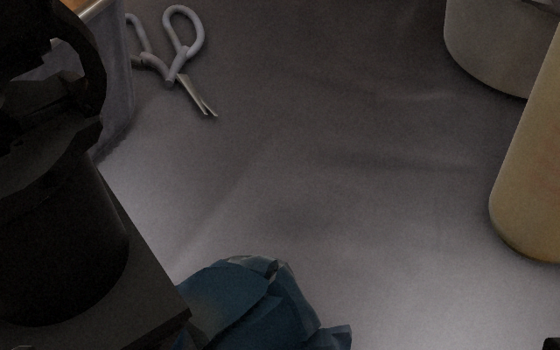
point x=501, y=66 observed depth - 577 millimetres
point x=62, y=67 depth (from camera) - 434 millimetres
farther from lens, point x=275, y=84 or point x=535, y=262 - Point x=275, y=84
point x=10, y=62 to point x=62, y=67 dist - 277 millimetres
